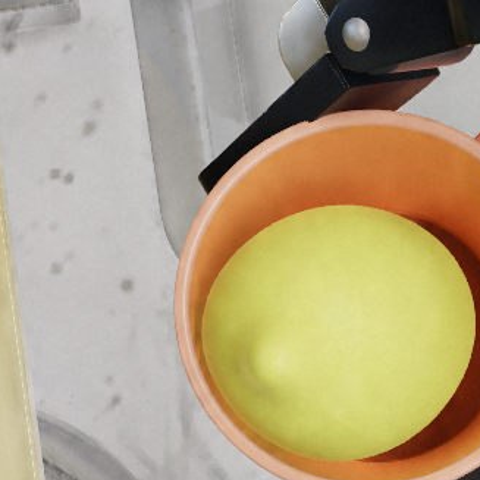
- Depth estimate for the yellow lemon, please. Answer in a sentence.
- It's roughly 42.1 cm from the lens.
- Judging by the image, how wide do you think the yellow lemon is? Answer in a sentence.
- That'd be about 4.0 cm.
